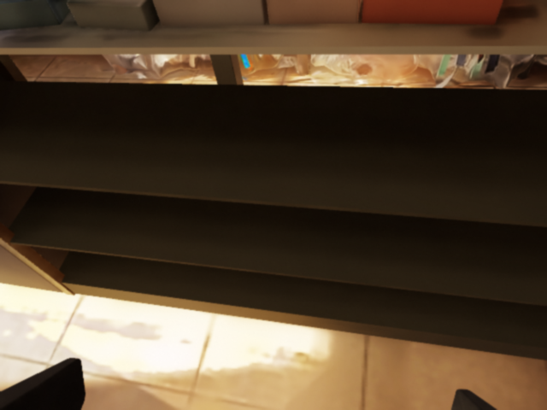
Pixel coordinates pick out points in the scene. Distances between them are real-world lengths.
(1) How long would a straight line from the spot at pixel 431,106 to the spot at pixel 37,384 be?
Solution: ~0.604 m.
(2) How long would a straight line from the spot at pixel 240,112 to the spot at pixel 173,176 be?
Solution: ~0.156 m.
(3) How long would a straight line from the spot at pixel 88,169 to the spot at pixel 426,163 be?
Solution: ~0.490 m.
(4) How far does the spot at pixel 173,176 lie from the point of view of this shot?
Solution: ~0.558 m.
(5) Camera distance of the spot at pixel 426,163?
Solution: ~0.518 m.
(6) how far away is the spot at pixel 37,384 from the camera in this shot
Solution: ~0.086 m.
